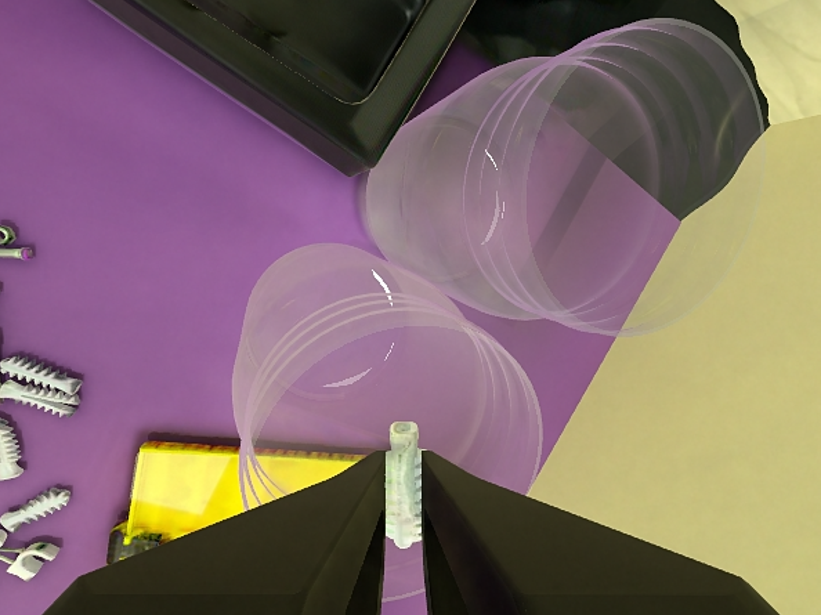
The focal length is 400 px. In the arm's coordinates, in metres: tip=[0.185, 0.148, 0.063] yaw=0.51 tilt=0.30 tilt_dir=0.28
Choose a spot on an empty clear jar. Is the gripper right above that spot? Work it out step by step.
Empty clear jar: at (536, 205)
Where the gripper would land: (332, 328)
Offset right in the image ≈ 0.112 m
Offset up in the image ≈ 0.068 m
Image right, in the arm's axes = (cos(yaw), sin(yaw)) = (cos(0.51), sin(0.51)) = (0.873, 0.488)
Image up, in the arm's axes = (-sin(yaw), cos(yaw)) = (-0.488, 0.873)
Move = offset right × image right + offset up × image up = 0.112 × (0.873, 0.488) + 0.068 × (-0.488, 0.873) = (0.065, 0.114) m
New position = tip + move = (0.185, 0.148) + (0.065, 0.114) = (0.250, 0.262) m
Length of the move = √(0.065² + 0.114²) = 0.131 m
Lined up (within 0.02 m)? 0.131 ≥ 0.02, so no
